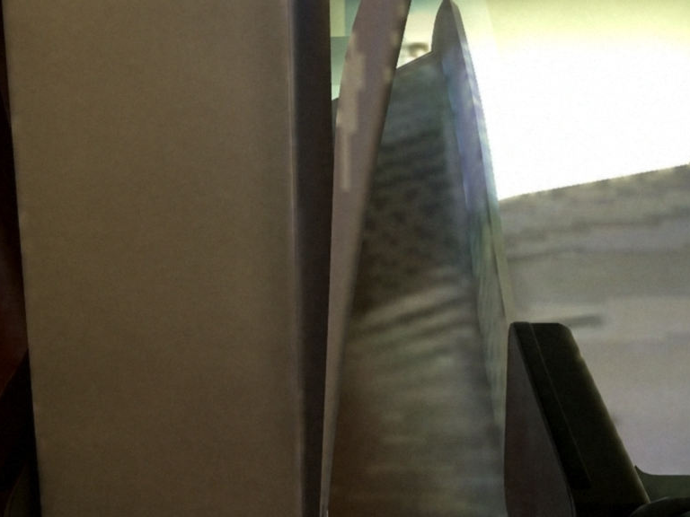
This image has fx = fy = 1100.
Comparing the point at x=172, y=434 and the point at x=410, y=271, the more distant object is the point at x=410, y=271.
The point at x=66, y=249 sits 8.6 centimeters from the camera.
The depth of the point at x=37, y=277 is 8.6 centimeters.
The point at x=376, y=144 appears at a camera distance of 8.4 centimeters.
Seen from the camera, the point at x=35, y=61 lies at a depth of 8.3 centimeters.
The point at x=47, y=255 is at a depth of 8.6 centimeters.
